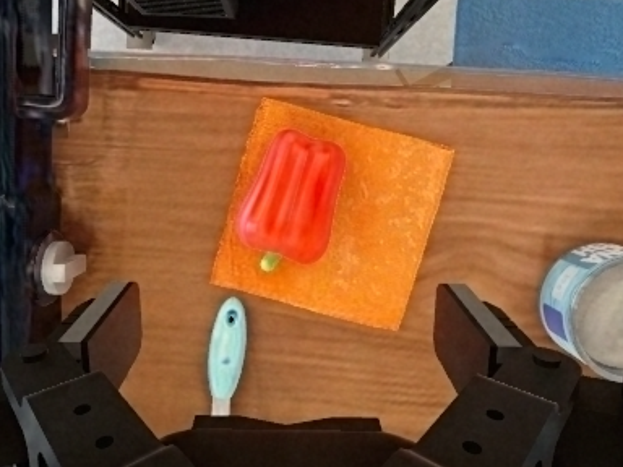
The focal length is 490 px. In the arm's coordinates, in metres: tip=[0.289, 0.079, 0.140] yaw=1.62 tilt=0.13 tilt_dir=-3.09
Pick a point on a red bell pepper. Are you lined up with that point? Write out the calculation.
Red bell pepper: at (284, 187)
Where the gripper would land: (286, 250)
Gap right in the picture ≈ -0.001 m
Gap up in the picture ≈ 0.029 m
Picture right, in the arm's axes = (cos(yaw), sin(yaw)) = (cos(1.62), sin(1.62)) = (-0.049, 0.999)
Picture up, in the arm's axes = (-sin(yaw), cos(yaw)) = (-0.999, -0.049)
Move = gap right × picture right + gap up × picture up = -0.001 × (-0.049, 0.999) + 0.029 × (-0.999, -0.049) = (-0.029, -0.002) m
Target = tip + move = (0.289, 0.079) + (-0.029, -0.002) = (0.260, 0.077) m
Distance to move = √((-0.029)² + (-0.002)²) = 0.029 m
Lined up (within 0.02 m)? 0.029 ≥ 0.02, so no
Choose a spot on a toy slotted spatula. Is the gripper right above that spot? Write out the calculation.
Toy slotted spatula: at (227, 342)
Where the gripper would land: (286, 250)
Gap right in the picture ≈ -0.032 m
Gap up in the picture ≈ -0.059 m
Picture right, in the arm's axes = (cos(yaw), sin(yaw)) = (cos(1.62), sin(1.62)) = (-0.049, 0.999)
Picture up, in the arm's axes = (-sin(yaw), cos(yaw)) = (-0.999, -0.049)
Move = gap right × picture right + gap up × picture up = -0.032 × (-0.049, 0.999) + (-0.059) × (-0.999, -0.049) = (0.061, -0.029) m
Target = tip + move = (0.289, 0.079) + (0.061, -0.029) = (0.350, 0.050) m
Distance to move = √(0.061² + (-0.029)²) = 0.068 m
Lined up (within 0.02 m)? 0.068 ≥ 0.02, so no
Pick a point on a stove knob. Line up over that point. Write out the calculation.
Stove knob: at (62, 261)
Where the gripper would land: (286, 250)
Gap right in the picture ≈ -0.115 m
Gap up in the picture ≈ -0.010 m
Picture right, in the arm's axes = (cos(yaw), sin(yaw)) = (cos(1.62), sin(1.62)) = (-0.049, 0.999)
Picture up, in the arm's axes = (-sin(yaw), cos(yaw)) = (-0.999, -0.049)
Move = gap right × picture right + gap up × picture up = -0.115 × (-0.049, 0.999) + (-0.010) × (-0.999, -0.049) = (0.016, -0.114) m
Target = tip + move = (0.289, 0.079) + (0.016, -0.114) = (0.305, -0.035) m
Distance to move = √(0.016² + (-0.114)²) = 0.115 m
Lined up to begin with (within 0.02 m)? 0.115 ≥ 0.02, so no
